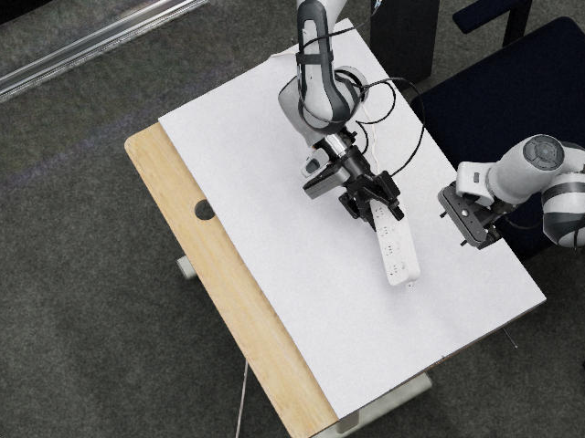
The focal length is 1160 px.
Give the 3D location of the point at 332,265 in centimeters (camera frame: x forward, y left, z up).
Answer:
(248.6, -8.5, -9.8)

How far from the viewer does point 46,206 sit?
10.871 feet

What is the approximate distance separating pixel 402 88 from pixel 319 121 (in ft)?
3.92

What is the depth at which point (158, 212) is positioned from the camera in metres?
3.29

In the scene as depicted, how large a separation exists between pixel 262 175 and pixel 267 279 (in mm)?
245

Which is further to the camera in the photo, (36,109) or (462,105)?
(36,109)

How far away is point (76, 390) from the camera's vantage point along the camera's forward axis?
3.10 meters

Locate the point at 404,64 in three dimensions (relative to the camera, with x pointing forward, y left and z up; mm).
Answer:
(3254, -312, 432)

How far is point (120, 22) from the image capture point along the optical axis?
348.1 cm

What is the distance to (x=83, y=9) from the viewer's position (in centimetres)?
356.0

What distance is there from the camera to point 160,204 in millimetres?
2580

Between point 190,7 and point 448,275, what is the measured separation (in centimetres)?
144.8

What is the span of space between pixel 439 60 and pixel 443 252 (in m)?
1.10

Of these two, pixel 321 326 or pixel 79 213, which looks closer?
pixel 321 326

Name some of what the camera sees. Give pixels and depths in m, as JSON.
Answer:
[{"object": "white power strip", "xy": [404, 268], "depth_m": 2.361}]

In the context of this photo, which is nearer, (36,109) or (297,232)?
(297,232)

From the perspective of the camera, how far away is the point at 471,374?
10.082 feet

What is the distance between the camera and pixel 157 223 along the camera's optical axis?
3278mm
